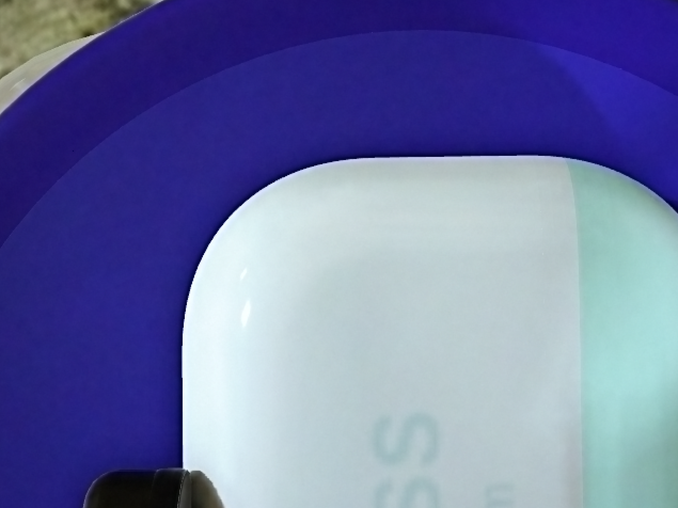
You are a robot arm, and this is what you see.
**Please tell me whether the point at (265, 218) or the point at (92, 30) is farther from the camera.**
The point at (92, 30).

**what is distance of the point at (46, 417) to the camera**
It's 0.120 m away.

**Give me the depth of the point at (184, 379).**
Depth: 0.104 m.

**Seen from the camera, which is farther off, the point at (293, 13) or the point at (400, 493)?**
It would be the point at (293, 13).

